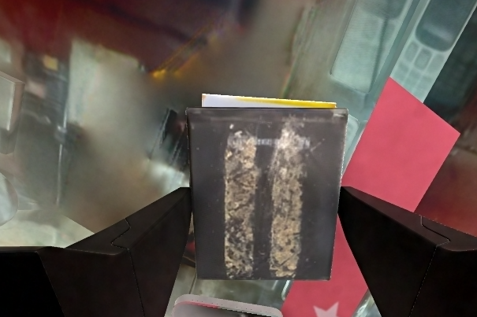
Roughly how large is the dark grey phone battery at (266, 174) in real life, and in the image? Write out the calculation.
Actual span ≈ 7.4 cm
Edges: (265, 280), (267, 107)
Apparent span = sqrt((267 - 265)^2 + (280 - 107)^2) = 173 px
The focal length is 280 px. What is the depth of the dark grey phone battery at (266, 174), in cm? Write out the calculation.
Distance = focal length * actual span / apparent span = 280 * 7.4 / 173 = 12.0 cm
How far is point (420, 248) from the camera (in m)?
0.07
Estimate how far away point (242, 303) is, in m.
0.16
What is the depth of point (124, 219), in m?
0.08
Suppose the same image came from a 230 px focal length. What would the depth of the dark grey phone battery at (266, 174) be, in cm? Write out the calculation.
Distance = focal length * actual span / apparent span = 230 * 7.4 / 173 = 9.8 cm
